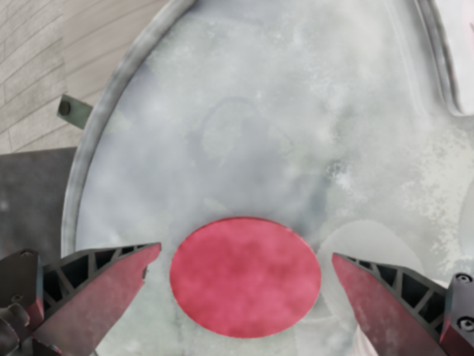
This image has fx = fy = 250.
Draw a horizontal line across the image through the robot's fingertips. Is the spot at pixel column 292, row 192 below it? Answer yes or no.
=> No.
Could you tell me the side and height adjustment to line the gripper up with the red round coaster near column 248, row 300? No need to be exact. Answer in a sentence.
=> It needs 0 centimetres to the right and 4 centimetres down.
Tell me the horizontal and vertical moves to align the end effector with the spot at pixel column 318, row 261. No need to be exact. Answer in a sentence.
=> Move the gripper 4 centimetres to the right and 1 centimetre down.
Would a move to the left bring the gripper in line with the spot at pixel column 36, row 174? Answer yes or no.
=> yes
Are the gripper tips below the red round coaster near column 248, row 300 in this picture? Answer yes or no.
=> No.
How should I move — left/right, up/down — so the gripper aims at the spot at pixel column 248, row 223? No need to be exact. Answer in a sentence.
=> Move the gripper 0 centimetres to the right and 1 centimetre up.
